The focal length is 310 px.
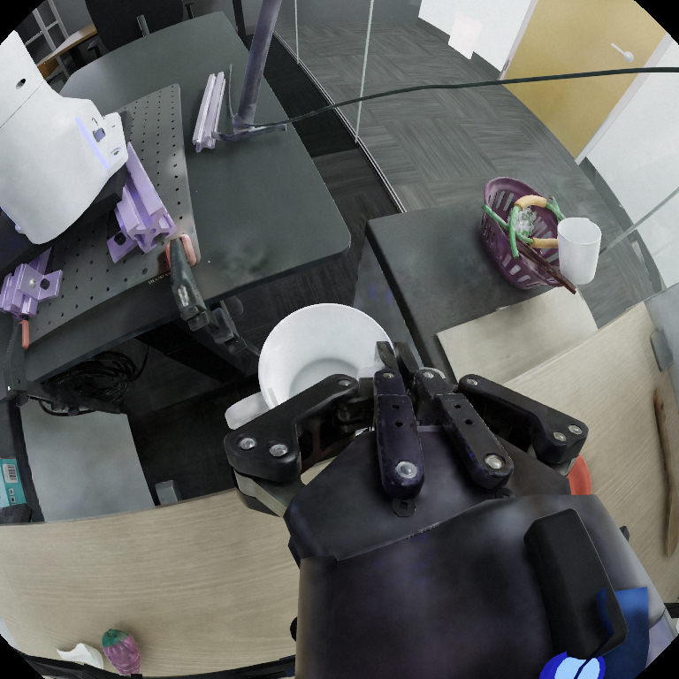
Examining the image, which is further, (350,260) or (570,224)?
(350,260)

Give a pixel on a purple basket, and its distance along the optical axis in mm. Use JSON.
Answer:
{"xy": [552, 216], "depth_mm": 440}

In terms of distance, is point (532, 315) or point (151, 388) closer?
point (532, 315)

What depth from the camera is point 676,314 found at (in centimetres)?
25.9

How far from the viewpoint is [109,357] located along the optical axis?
347 mm

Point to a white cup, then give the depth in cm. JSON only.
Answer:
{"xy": [583, 240], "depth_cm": 37.7}

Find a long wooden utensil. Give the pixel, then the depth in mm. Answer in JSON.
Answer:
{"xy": [664, 451], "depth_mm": 243}

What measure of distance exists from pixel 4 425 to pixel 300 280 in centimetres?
102.2

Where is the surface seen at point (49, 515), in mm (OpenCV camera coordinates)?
(-623, 379, 377)

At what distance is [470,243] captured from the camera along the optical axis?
510 millimetres

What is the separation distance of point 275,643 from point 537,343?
1.846 feet

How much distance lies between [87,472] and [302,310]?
846 mm

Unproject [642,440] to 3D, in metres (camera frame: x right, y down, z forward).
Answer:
(0.402, 0.135, 0.255)

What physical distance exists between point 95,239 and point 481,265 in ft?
1.942

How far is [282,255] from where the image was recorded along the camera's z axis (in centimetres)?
30.0

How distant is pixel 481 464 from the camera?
0.231 feet

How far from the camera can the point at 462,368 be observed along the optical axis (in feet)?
1.457

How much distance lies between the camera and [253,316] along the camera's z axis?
1062 mm

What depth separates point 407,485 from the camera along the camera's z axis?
6.6cm

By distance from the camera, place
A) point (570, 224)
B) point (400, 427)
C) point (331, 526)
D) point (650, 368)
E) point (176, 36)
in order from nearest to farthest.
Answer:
point (331, 526) → point (400, 427) → point (650, 368) → point (570, 224) → point (176, 36)
